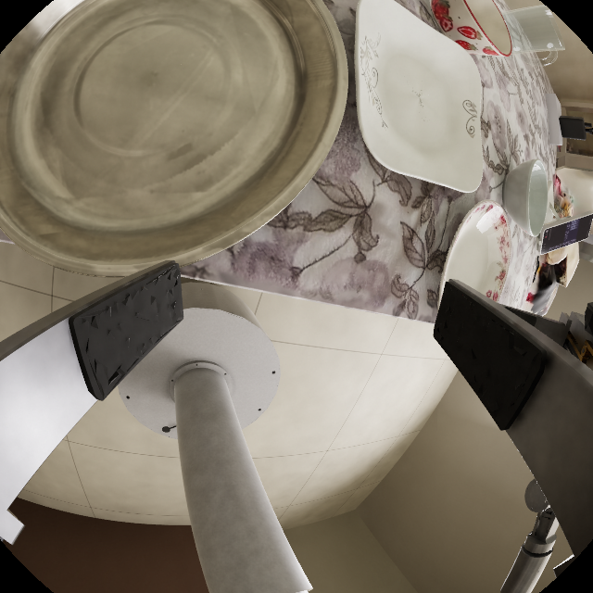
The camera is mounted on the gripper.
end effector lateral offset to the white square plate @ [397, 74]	7 centimeters to the right.
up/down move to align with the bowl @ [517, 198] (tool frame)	7 centimeters up.
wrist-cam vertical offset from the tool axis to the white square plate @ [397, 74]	16 centimeters up.
